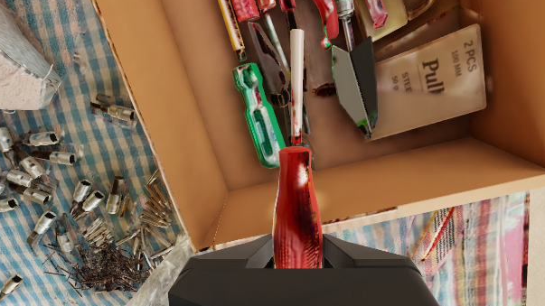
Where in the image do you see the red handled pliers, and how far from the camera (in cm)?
(347, 81), 23.2 cm

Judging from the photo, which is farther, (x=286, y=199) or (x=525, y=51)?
(x=525, y=51)

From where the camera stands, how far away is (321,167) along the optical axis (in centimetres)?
26.9

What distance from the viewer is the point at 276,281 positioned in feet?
0.28

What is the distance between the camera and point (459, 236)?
27.7 centimetres

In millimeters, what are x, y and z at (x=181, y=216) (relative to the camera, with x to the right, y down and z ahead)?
(-54, 39, 193)

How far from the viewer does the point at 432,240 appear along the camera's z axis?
281 mm

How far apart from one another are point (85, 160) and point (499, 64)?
1.058 feet

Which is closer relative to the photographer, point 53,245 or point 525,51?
point 525,51

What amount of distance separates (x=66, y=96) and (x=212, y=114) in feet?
0.39

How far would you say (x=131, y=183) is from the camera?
0.29 meters

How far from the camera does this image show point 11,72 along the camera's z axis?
0.23 meters

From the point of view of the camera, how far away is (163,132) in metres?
0.20

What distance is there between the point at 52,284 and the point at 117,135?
0.553 ft

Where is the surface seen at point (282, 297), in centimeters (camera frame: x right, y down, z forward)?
(0.3, 3.8, 8.0)

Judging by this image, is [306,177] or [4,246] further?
[4,246]

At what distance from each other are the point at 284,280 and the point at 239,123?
0.19 m

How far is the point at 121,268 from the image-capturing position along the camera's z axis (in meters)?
0.30
